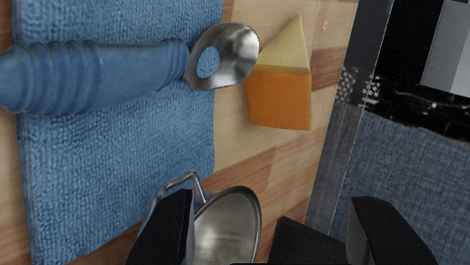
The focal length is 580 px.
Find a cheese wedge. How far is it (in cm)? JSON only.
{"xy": [275, 95], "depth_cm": 29.0}
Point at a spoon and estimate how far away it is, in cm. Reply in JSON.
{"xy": [55, 90], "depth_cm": 15.9}
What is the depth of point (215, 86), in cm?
25.0
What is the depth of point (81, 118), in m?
0.187
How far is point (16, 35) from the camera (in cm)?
16.0
